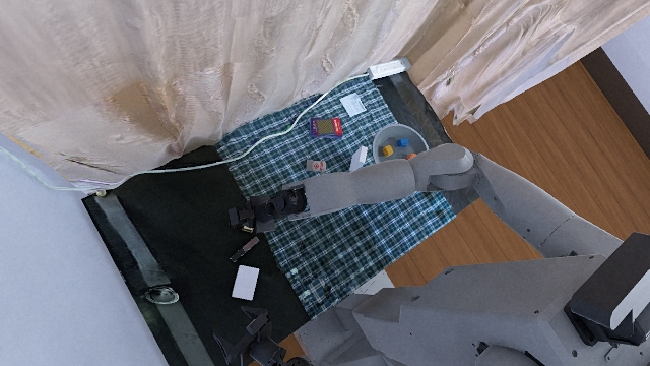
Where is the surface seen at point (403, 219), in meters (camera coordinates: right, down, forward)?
(0.281, 0.129, 1.268)

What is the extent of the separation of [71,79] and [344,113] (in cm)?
88.4

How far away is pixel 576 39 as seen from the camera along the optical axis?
3.444 ft

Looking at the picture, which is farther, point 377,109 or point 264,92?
point 377,109

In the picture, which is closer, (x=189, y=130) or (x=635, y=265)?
(x=635, y=265)

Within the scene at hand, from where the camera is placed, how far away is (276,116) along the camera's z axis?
4.062 ft

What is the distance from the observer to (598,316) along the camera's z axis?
1.377 feet

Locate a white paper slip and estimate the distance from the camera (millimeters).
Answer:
(352, 107), 1332 millimeters

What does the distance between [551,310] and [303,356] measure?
549mm

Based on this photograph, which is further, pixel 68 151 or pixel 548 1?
pixel 548 1

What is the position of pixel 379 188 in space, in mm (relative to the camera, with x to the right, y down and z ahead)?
(135, 14, 883)

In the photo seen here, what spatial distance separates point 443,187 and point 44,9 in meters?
0.856

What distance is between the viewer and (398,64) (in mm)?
1416

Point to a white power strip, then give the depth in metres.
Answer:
(393,69), 1.401 metres

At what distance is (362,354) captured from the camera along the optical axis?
141.6cm

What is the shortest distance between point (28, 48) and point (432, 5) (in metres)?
1.046

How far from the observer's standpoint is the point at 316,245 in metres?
1.152

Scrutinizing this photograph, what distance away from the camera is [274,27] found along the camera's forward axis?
754mm

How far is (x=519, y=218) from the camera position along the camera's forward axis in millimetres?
801
